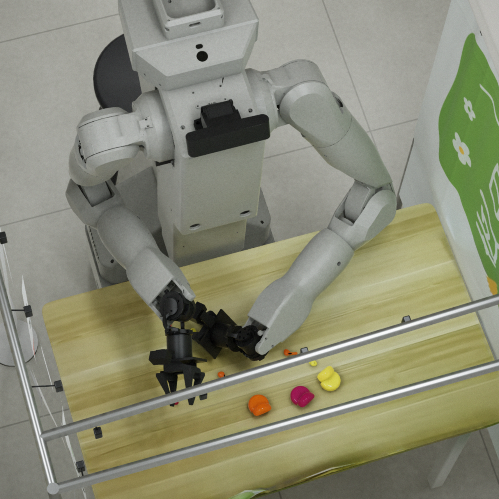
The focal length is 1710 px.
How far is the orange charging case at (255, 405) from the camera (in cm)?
427.5
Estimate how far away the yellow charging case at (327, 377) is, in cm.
427.5
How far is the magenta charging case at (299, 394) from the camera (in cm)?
431.6
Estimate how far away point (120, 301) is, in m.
4.159
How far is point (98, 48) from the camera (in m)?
5.268
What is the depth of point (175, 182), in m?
3.765
